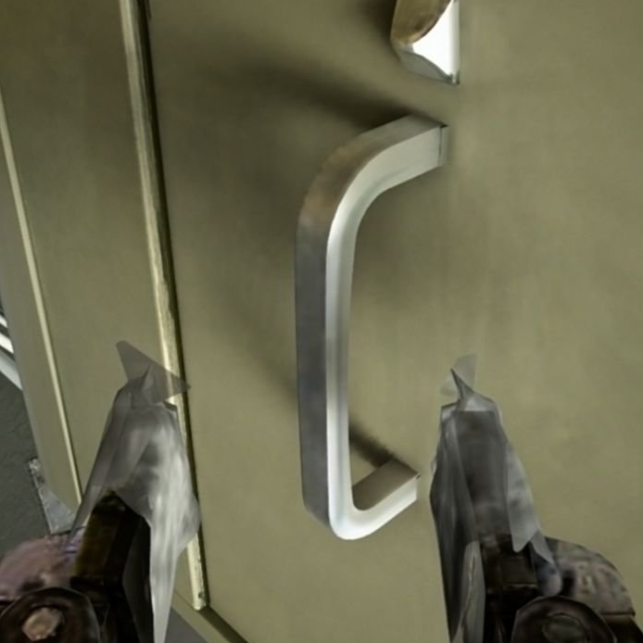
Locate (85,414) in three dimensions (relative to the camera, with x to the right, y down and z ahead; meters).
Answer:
(-0.095, 0.037, 0.341)

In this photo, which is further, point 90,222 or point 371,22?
point 90,222

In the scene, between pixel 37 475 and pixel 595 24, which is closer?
pixel 595 24

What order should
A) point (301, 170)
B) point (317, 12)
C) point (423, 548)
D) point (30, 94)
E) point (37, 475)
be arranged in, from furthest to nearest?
point (37, 475) > point (30, 94) > point (423, 548) > point (301, 170) > point (317, 12)

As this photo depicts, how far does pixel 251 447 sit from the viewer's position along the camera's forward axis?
260mm

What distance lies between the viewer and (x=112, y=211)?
25.7 centimetres

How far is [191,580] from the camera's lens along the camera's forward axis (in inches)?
12.80

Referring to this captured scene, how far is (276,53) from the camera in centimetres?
18.4

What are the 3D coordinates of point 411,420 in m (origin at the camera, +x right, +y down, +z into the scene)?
(0.021, 0.023, 0.198)

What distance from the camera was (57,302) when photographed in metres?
0.32

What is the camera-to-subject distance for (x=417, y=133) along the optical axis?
0.502 feet

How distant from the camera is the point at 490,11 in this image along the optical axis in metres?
0.14

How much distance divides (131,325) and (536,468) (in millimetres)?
151

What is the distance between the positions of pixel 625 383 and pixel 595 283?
0.062 ft

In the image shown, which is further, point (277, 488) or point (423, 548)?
point (277, 488)

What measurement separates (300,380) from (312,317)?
1.7 centimetres

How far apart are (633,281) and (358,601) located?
0.14 metres

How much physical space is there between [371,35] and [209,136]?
64 millimetres

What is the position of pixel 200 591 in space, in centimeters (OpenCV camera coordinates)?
(-4.7, 10.5, 33.0)

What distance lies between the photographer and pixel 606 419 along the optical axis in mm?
156

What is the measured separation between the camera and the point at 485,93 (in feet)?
0.49

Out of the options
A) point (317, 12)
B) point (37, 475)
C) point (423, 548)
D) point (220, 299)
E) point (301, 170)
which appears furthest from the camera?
point (37, 475)

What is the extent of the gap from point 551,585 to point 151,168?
16.5 centimetres
